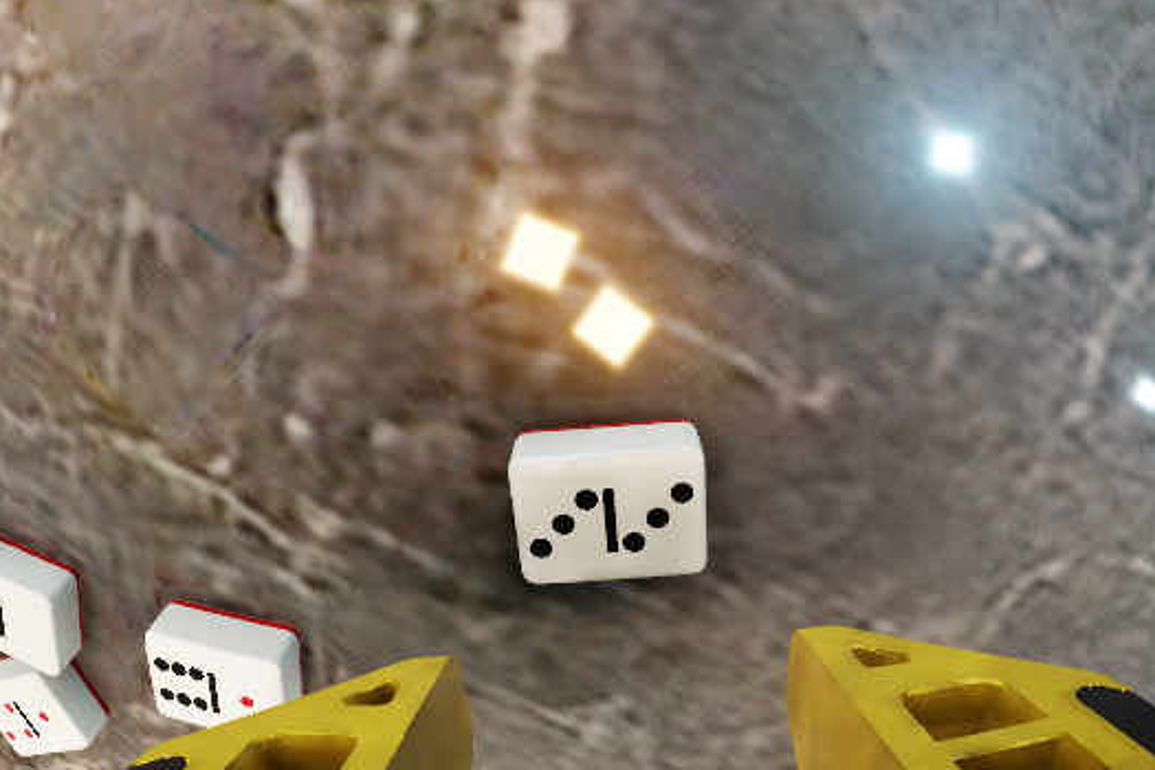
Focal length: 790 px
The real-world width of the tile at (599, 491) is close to 29mm.
